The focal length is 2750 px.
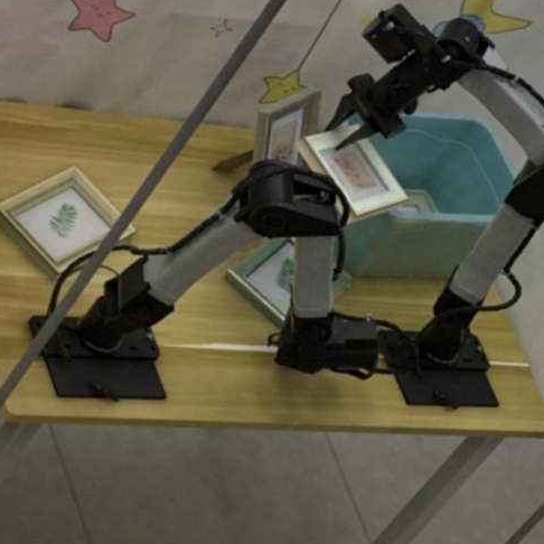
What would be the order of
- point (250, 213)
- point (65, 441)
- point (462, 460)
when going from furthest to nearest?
point (65, 441) → point (462, 460) → point (250, 213)

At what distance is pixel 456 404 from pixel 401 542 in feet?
1.26

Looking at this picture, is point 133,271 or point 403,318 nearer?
point 133,271

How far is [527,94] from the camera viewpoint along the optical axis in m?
4.01

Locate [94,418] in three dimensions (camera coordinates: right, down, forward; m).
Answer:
(-0.250, 0.206, 3.883)

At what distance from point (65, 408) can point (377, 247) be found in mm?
676

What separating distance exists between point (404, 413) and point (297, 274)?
17.35 inches

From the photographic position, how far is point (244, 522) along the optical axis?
16.290 ft

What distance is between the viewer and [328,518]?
16.655 feet

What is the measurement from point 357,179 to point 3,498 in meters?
0.99

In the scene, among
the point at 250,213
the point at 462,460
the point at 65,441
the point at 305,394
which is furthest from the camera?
the point at 65,441

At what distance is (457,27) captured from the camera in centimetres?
398.6

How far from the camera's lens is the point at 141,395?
3.94 metres

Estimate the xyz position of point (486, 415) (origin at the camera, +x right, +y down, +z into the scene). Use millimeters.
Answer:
(335, 225, 4300)

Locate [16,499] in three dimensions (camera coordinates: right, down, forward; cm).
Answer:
(-43.9, 39.1, 473.2)

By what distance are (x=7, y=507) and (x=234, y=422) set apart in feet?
2.69

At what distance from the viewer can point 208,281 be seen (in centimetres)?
418.3

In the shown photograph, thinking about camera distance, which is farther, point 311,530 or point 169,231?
point 311,530

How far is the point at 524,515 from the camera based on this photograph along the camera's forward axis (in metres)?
5.35

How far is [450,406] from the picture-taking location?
4272 millimetres

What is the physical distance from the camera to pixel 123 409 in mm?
3920

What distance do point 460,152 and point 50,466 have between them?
3.044ft
